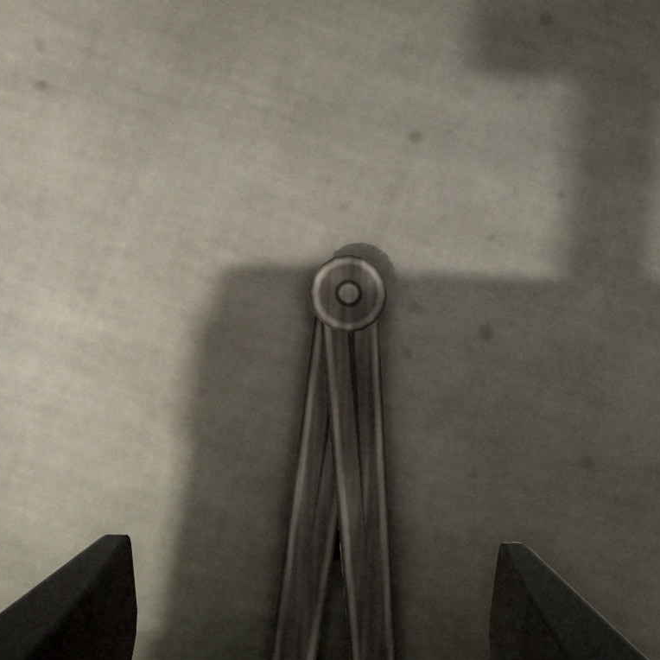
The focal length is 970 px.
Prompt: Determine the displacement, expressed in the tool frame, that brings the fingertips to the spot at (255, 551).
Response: 1.1 centimetres left, 2.1 centimetres down, 3.0 centimetres forward

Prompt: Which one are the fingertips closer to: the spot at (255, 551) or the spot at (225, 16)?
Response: the spot at (255, 551)

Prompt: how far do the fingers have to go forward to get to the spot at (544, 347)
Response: 4.7 centimetres

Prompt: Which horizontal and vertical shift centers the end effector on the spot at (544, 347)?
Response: 3.5 centimetres right, 0.5 centimetres up

